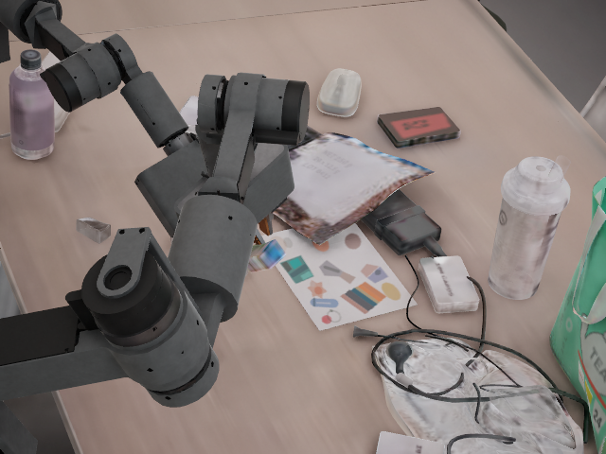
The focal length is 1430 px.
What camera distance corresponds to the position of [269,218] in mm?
1622

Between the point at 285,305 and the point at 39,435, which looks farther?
the point at 39,435

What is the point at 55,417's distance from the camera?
2.777m

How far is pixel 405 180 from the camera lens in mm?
2133

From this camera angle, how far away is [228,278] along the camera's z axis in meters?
1.235

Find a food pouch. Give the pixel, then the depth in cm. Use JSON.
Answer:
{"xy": [343, 162], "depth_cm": 219.7}

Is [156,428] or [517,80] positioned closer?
[156,428]

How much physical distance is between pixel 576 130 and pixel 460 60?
0.261 m

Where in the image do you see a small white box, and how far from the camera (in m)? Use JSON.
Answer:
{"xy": [436, 271], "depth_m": 2.027}

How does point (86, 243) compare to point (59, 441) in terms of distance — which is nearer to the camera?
point (86, 243)

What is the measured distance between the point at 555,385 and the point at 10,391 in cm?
90.1

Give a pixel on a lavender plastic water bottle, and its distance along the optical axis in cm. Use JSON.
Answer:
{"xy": [38, 140], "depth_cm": 214.8}

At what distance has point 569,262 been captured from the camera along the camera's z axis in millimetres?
2102

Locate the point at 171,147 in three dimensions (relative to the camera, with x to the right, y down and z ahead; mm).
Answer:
(-160, -97, 1737)

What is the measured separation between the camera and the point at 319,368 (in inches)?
74.07

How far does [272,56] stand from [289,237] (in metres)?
0.496

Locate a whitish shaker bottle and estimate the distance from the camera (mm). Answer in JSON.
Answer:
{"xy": [522, 260], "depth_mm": 1972}

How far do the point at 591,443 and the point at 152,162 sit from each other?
2.634 ft

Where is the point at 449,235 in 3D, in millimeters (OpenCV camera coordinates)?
(218, 13, 2125)

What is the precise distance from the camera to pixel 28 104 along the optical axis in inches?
82.84

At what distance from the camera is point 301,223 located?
2097mm
